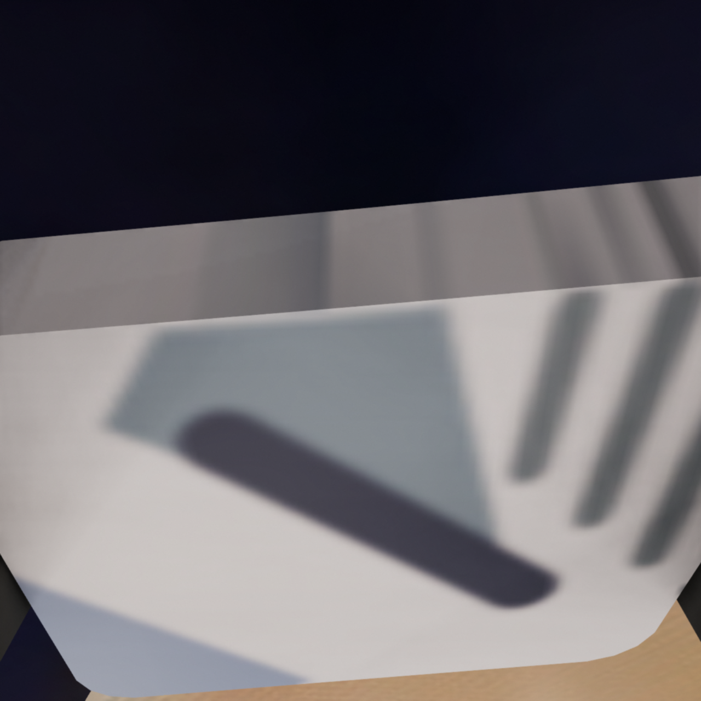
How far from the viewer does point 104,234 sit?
0.07m

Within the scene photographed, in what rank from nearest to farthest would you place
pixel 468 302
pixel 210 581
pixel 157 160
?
1. pixel 468 302
2. pixel 210 581
3. pixel 157 160

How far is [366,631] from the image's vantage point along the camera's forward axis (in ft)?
0.30

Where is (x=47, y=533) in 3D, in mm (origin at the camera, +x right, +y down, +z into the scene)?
(-29, 18, 79)

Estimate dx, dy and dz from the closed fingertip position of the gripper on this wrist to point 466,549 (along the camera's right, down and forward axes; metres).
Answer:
(0.011, 0.003, -0.007)

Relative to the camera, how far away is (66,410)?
6.7 centimetres

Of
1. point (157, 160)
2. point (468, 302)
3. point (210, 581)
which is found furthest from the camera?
point (157, 160)

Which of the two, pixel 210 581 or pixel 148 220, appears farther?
pixel 148 220

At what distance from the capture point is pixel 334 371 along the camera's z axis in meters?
0.06

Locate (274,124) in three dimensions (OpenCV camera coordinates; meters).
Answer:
(-0.011, -0.032, 0.115)

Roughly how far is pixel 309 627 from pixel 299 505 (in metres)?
0.02

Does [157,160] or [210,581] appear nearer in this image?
[210,581]

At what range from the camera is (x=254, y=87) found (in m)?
0.11

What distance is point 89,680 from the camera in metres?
0.10

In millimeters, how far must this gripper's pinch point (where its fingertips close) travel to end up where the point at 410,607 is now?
13

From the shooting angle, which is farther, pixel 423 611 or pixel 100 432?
pixel 423 611

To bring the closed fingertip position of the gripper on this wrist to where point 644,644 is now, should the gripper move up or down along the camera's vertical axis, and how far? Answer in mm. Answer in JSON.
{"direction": "down", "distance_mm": 63}

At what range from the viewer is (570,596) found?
0.09 meters

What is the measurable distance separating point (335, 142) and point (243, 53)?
0.69 inches

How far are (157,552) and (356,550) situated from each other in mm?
20

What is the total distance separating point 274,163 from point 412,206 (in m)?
0.06

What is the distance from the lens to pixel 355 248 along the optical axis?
0.06 meters

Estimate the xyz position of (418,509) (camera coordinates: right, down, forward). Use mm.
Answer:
(6, 15, 77)

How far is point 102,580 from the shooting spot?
0.279ft

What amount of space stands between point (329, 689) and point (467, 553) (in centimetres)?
17.7

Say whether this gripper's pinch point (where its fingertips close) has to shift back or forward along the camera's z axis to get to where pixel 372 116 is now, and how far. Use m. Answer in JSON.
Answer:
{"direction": "forward", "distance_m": 0.026}
